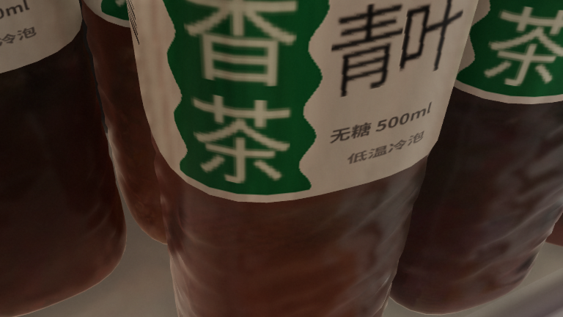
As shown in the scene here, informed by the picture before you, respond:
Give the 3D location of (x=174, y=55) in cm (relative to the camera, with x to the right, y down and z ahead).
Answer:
(-1.6, -1.5, 8.7)

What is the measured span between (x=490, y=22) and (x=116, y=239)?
0.427 feet

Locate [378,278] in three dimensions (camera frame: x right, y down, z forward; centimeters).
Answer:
(2.3, 2.8, 13.6)

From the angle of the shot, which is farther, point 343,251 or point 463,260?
point 463,260

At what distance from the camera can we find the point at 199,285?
0.422 feet

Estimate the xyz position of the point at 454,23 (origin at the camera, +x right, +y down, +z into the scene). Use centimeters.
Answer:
(2.7, -2.1, 9.1)

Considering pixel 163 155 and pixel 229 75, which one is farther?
pixel 163 155

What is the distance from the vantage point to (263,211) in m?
0.105

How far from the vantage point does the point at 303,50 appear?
0.269 feet

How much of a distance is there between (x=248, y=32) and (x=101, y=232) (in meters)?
0.119

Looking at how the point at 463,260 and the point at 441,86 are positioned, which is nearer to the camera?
the point at 441,86

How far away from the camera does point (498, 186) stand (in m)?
0.146

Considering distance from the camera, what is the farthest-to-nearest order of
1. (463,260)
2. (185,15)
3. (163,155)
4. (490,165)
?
(463,260) > (490,165) > (163,155) > (185,15)

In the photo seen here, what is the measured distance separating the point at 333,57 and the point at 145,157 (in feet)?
0.340

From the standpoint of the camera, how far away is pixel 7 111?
0.134 m

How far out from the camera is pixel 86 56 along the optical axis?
0.496 feet

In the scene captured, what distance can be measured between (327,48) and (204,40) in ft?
0.057

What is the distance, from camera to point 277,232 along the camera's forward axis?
0.361ft

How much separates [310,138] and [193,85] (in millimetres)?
20

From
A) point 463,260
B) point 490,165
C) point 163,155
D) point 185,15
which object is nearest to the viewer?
point 185,15

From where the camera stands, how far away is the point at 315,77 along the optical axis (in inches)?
3.39

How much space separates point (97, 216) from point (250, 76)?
10.7cm

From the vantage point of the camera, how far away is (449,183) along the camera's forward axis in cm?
14.8
